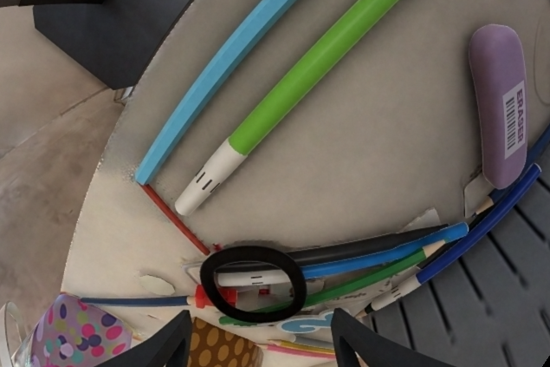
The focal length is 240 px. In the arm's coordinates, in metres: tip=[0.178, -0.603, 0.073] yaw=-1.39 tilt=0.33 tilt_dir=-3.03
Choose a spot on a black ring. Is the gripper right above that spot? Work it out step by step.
Black ring: pixel (301, 293)
Spot straight below the gripper: (262, 282)
Offset right in the picture ≈ 0.021 m
Offset up in the picture ≈ 0.002 m
Picture right, in the arm's axes = (cos(yaw), sin(yaw)) = (cos(-1.39), sin(-1.39)) = (0.180, -0.984)
Picture up, in the arm's axes = (-sin(yaw), cos(yaw)) = (0.984, 0.180)
Move = offset right × picture right + offset up × picture up = 0.021 × (0.180, -0.984) + 0.002 × (0.984, 0.180) = (0.006, -0.020) m
Target = tip + move = (0.178, -0.603) + (0.006, -0.020) = (0.184, -0.623) m
Distance to move = √(0.006² + (-0.020)²) = 0.021 m
Lined up (within 0.02 m)? 0.021 ≥ 0.02, so no
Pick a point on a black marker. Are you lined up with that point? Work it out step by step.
Black marker: pixel (330, 253)
Spot straight below the gripper: (262, 282)
Offset right in the picture ≈ 0.032 m
Offset up in the picture ≈ 0.027 m
Picture right, in the arm's axes = (cos(yaw), sin(yaw)) = (cos(-1.39), sin(-1.39)) = (0.180, -0.984)
Picture up, in the arm's axes = (-sin(yaw), cos(yaw)) = (0.984, 0.180)
Move = offset right × picture right + offset up × picture up = 0.032 × (0.180, -0.984) + 0.027 × (0.984, 0.180) = (0.032, -0.027) m
Target = tip + move = (0.178, -0.603) + (0.032, -0.027) = (0.210, -0.630) m
Distance to move = √(0.032² + (-0.027)²) = 0.042 m
Lined up (within 0.02 m)? 0.042 ≥ 0.02, so no
